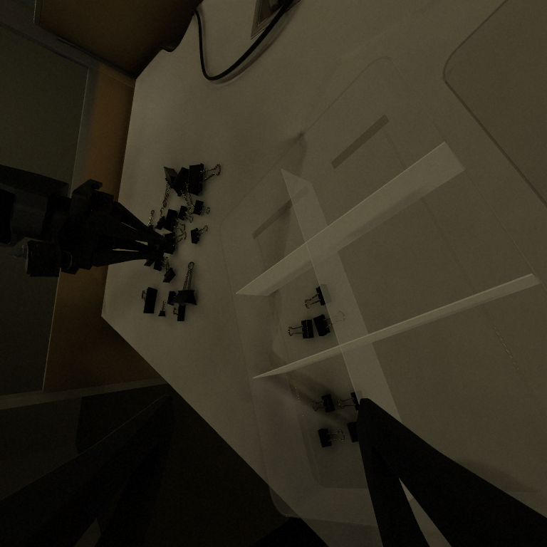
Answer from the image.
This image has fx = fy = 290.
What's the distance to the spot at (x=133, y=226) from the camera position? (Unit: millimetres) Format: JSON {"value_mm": 373}
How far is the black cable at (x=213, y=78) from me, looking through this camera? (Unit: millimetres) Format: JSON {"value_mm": 514}
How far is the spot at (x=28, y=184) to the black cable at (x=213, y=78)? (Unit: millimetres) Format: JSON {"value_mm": 364}
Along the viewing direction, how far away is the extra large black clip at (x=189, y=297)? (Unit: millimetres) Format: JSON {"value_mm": 513}
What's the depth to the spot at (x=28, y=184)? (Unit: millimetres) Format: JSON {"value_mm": 300}
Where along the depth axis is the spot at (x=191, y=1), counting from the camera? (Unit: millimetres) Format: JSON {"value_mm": 637}
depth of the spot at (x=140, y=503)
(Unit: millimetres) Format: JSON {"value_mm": 79}
